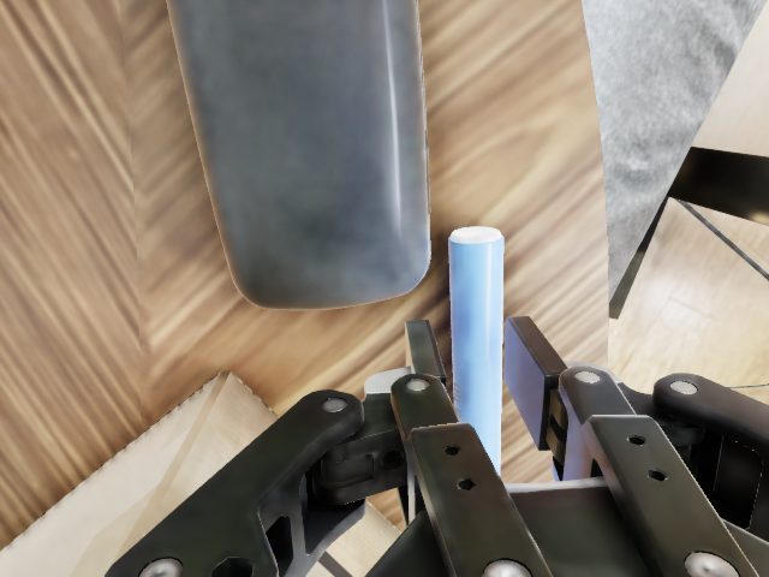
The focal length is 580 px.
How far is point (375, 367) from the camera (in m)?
0.210
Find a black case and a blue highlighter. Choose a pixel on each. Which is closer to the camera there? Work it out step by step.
Black case: pixel (322, 103), depth ≈ 14.7 cm
Blue highlighter: pixel (480, 386), depth ≈ 19.5 cm
Comparison: 14.7 < 19.5
Answer: black case
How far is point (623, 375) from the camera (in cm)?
129.0
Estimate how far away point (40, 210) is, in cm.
18.8
